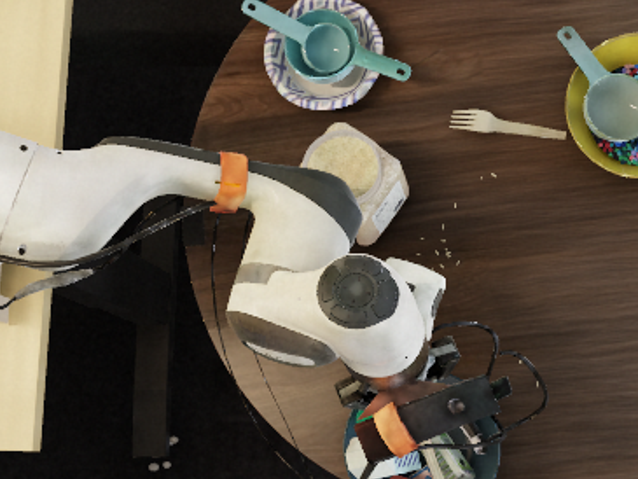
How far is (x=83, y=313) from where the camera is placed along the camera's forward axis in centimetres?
267.1

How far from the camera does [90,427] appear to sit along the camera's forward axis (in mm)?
2620

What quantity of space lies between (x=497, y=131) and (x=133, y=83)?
4.672ft

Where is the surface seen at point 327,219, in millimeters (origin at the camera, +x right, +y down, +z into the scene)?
(8, -19, 1150)

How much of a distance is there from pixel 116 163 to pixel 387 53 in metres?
0.54

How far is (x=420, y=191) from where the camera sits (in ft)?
4.93

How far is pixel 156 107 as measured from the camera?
2.73 m

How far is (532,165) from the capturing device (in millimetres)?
1487

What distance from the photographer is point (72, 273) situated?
1.26 meters

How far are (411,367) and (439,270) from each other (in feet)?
1.01

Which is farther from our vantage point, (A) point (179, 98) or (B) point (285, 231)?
(A) point (179, 98)

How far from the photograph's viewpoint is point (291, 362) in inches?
45.87

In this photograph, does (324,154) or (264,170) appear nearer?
(264,170)

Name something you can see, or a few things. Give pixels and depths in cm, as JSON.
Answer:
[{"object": "teal utensil", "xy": [624, 95], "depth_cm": 145.0}, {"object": "small teal measuring cup", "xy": [332, 41], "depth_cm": 153.9}]

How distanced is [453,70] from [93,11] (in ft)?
4.86

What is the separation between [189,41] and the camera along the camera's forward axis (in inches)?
108.37

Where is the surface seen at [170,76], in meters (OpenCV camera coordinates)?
(-0.331, -0.364, 2.743)

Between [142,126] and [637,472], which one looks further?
[142,126]
